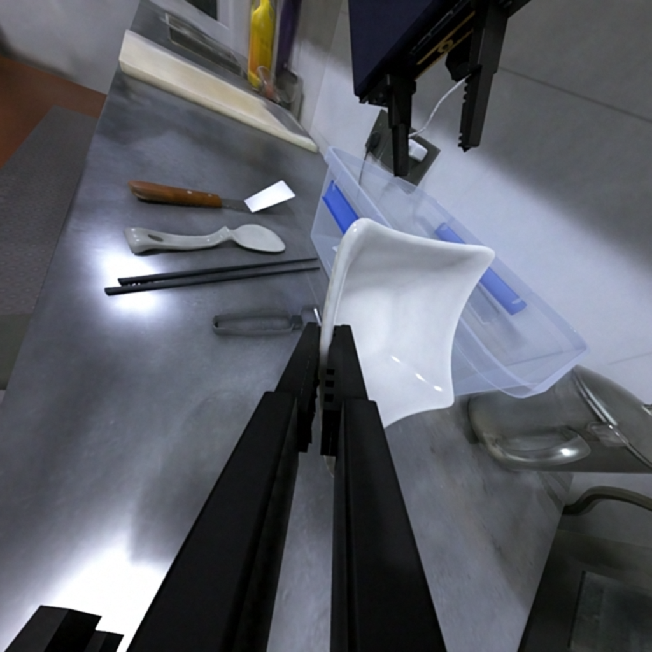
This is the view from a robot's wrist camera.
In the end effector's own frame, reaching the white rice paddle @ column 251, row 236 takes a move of 0.139 m left, 0.024 m up and 0.267 m forward.
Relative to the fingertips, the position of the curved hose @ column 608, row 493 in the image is lower.
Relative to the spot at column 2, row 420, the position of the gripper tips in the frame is higher.
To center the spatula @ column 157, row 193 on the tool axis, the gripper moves 0.254 m left and 0.080 m up.
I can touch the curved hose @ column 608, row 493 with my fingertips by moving 0.330 m right, 0.241 m down and 0.065 m forward.
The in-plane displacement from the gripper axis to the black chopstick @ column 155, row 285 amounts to 0.192 m left and 0.017 m down.
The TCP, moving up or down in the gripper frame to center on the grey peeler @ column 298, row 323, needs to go 0.071 m down.
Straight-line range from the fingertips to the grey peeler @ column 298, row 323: 0.173 m.
